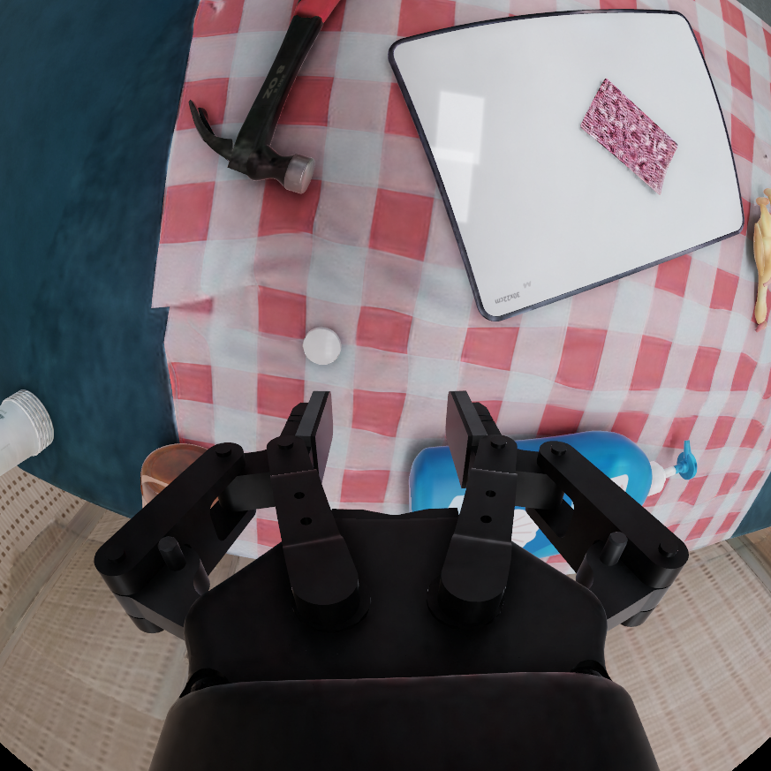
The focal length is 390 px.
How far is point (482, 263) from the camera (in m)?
0.276
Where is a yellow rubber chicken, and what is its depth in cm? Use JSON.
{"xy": [769, 246], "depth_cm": 24.0}
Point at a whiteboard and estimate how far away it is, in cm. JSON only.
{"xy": [514, 198], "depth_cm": 26.2}
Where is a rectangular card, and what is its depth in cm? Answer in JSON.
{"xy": [623, 127], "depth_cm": 24.1}
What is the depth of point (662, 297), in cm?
28.6
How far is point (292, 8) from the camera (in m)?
0.224
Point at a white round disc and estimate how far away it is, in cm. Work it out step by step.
Pixel: (318, 348)
Opposite edges: (302, 345), (340, 345)
Size in pixels = 340 - 302 = 38 px
Actual size: about 2.9 cm
Depth = focal length * actual size / size in pixels = 390 * 2.9 / 38 = 29.8 cm
